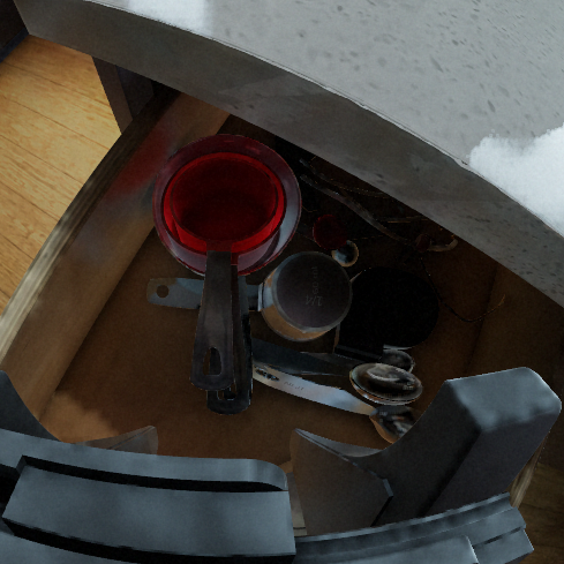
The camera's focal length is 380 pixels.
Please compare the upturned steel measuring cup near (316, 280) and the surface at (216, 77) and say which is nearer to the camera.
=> The surface at (216, 77)
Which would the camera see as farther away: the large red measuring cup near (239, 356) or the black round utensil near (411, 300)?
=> The black round utensil
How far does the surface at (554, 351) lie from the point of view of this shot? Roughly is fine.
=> 17 cm
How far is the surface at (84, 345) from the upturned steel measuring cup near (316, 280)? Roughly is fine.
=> 15 cm
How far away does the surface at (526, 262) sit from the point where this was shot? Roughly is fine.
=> 13 cm
